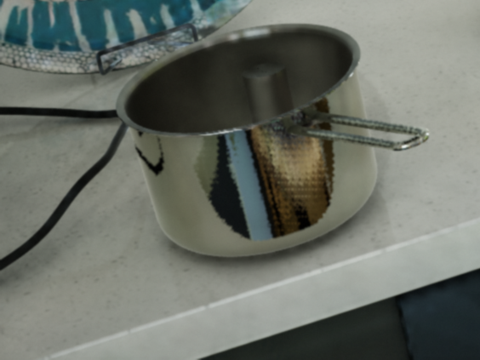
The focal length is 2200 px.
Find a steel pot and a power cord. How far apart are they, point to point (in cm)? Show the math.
Steel pot: at (218, 169), depth ≈ 145.4 cm
Power cord: at (99, 168), depth ≈ 158.8 cm
Difference across the image ≈ 9.3 cm
Depth difference = 158.8 - 145.4 = 13.4 cm
Total distance = √(difference across the image² + depth difference²) = √(9.3² + 13.4²) = 16.3 cm
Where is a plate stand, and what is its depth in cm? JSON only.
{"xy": [162, 43], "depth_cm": 183.6}
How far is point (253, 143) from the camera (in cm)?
144.4
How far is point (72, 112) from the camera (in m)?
1.772
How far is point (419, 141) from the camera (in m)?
1.334
